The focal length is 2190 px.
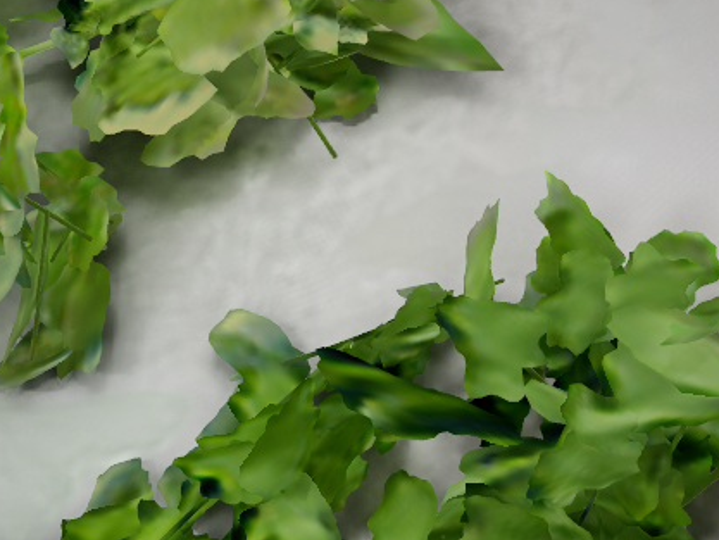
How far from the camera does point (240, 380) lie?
0.42 m

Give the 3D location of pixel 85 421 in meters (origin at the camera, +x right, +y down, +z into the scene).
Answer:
(-0.053, 0.029, 0.419)

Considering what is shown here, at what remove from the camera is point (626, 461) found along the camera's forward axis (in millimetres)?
364

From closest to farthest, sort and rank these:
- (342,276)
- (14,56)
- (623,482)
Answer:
(623,482)
(14,56)
(342,276)

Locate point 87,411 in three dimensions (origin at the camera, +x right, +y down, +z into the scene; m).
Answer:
(-0.052, 0.027, 0.420)

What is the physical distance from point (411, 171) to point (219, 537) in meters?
0.09

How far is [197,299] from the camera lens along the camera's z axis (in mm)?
430

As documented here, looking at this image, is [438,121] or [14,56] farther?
[438,121]

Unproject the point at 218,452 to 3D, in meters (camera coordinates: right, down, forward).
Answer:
(-0.025, 0.032, 0.381)

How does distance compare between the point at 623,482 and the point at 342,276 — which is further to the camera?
the point at 342,276

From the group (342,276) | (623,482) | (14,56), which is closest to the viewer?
(623,482)

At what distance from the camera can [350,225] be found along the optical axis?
1.431 ft

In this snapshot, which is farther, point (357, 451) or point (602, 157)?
point (602, 157)

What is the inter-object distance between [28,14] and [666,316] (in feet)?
0.55

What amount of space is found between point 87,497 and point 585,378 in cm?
9.7

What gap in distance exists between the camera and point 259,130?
44.5 centimetres

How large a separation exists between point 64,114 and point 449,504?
13.8cm

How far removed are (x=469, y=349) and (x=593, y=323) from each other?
0.02 metres

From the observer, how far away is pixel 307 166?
1.450 ft

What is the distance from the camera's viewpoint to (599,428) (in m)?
0.37

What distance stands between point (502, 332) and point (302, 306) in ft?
0.21

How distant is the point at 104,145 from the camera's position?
0.44 m

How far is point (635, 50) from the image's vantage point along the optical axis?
45.3 centimetres
